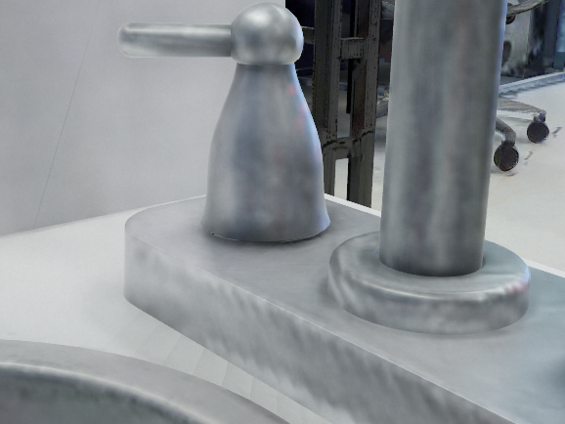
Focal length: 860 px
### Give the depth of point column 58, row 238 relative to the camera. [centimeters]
Around 23.8 centimeters.

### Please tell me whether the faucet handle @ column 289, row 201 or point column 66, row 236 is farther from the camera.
Point column 66, row 236.

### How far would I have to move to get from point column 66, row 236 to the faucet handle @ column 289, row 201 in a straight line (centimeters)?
Around 8.0 centimeters.

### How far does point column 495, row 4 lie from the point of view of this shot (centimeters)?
Around 14.1 centimeters.

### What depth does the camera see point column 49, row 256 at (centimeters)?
Around 22.4 centimeters.

